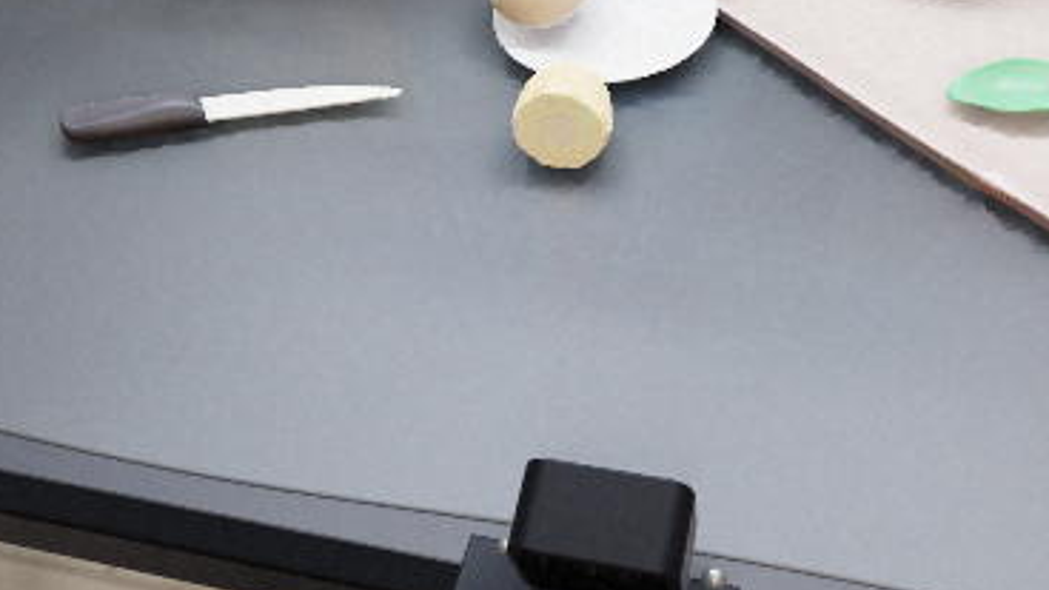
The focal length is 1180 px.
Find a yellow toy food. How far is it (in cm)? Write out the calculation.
Position in the image: (557, 98)
Edges: (562, 63), (562, 167)
Size in the image = 167 − 63 = 104 px
Actual size ≈ 4.1 cm
Depth = focal length × actual size / size in the image = 1180 × 4.1 / 104 = 46.5 cm
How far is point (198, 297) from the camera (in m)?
0.421
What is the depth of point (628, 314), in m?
0.414
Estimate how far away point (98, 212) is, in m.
0.451
